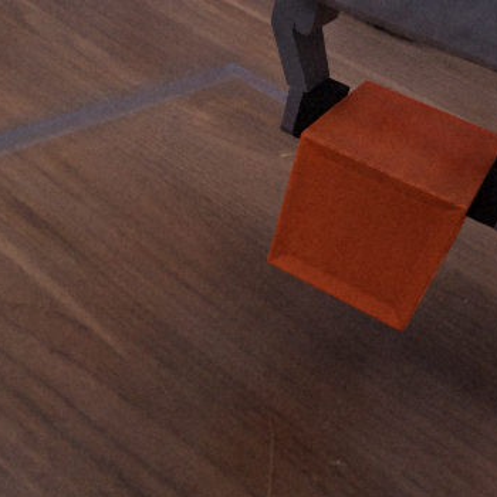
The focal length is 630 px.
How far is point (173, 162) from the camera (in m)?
0.36
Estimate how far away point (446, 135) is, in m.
0.20
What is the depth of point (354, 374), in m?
0.27
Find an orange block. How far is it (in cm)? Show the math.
Pixel: (350, 193)
Edge pixels: (323, 292), (422, 102)
Span in the image = √((422 − 323)² + (292 − 102)²) = 214 px
True span ≈ 7.3 cm
Distance = focal length × true span / span in the image = 630 × 7.3 / 214 = 21.5 cm
